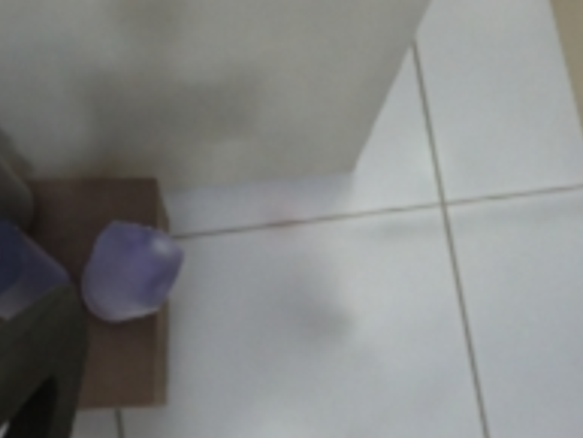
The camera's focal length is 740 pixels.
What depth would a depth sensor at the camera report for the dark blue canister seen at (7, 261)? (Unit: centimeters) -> 64.8 centimetres.
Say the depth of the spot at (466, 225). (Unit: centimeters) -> 110.0 centimetres.
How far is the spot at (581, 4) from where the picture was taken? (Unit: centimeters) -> 110.6 centimetres.
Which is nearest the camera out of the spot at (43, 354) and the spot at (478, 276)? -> The spot at (43, 354).
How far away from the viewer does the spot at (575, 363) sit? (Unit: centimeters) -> 106.1 centimetres.
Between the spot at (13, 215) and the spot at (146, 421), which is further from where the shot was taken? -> The spot at (146, 421).
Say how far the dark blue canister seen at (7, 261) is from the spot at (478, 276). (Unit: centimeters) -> 67.7 centimetres.
